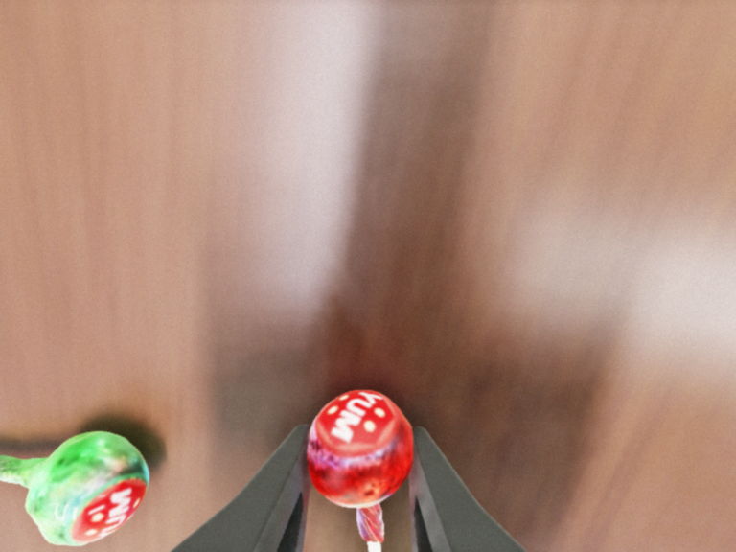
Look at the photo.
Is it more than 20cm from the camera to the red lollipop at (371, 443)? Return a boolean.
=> False
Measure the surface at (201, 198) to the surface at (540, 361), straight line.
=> About 9.3cm, straight-line.
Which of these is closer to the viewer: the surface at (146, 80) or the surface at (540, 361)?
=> the surface at (146, 80)
